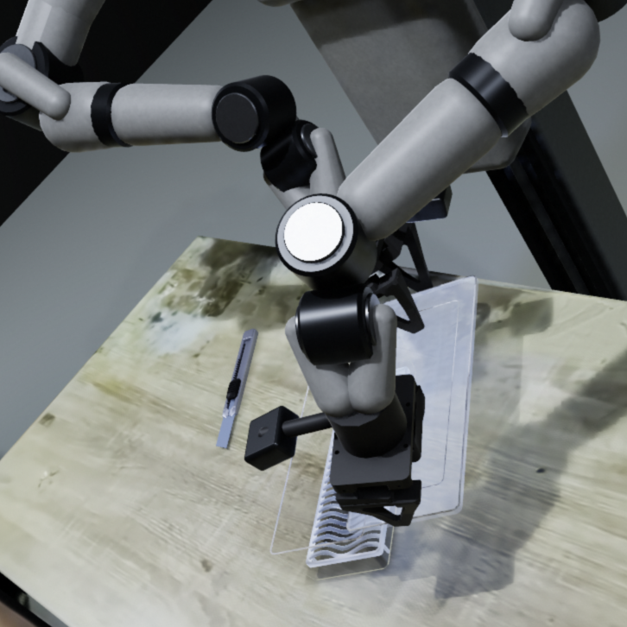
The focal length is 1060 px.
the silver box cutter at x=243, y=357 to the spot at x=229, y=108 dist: 47 cm.
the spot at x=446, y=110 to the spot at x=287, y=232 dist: 14 cm.
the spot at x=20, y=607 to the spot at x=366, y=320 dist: 177 cm.
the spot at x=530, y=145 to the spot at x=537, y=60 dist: 60 cm.
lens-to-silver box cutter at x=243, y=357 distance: 138 cm.
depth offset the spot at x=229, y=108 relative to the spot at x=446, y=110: 22 cm.
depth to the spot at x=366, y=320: 77 cm.
